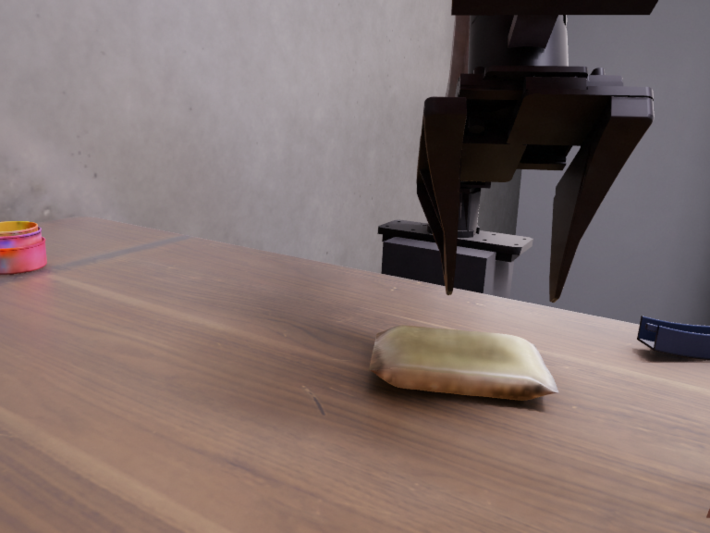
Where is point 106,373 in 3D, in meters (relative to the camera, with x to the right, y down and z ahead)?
(-0.164, 0.070, 0.374)

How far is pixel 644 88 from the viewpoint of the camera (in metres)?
0.29

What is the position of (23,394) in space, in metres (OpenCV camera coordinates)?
(-0.201, 0.078, 0.342)

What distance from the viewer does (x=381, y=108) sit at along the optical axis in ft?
5.42

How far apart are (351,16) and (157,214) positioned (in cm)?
77.0

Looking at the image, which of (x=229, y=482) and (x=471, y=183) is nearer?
(x=229, y=482)

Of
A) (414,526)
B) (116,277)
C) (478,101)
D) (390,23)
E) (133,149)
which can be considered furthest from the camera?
(390,23)

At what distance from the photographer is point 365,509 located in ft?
0.86

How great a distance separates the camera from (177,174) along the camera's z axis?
1020 mm

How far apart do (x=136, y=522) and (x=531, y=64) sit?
30.2 centimetres

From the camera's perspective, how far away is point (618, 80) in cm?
30.4

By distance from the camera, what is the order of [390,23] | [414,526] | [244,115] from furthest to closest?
[390,23] > [244,115] > [414,526]

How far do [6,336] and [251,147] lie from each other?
82.2cm

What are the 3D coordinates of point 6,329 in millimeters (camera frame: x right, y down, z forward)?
(-270, 49, 434)

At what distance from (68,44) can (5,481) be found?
0.72 m

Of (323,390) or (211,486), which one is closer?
(211,486)

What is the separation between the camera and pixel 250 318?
48.3 cm

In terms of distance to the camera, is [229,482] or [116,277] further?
[116,277]

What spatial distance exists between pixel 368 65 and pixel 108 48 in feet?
2.71

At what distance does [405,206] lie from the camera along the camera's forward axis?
1.89 meters

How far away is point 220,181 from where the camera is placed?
1.12 m

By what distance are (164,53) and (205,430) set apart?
0.81 meters

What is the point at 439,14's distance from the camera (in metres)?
1.90
